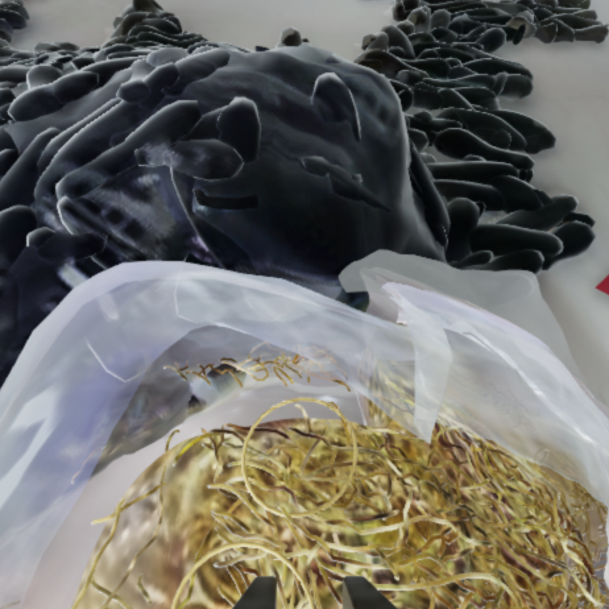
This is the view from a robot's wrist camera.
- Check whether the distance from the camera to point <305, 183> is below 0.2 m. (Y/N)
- Y
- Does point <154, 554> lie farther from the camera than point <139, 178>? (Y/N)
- N
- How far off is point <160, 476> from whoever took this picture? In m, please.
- 0.088 m, roughly.
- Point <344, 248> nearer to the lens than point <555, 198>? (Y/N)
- Y
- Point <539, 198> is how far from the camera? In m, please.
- 0.220 m or so.
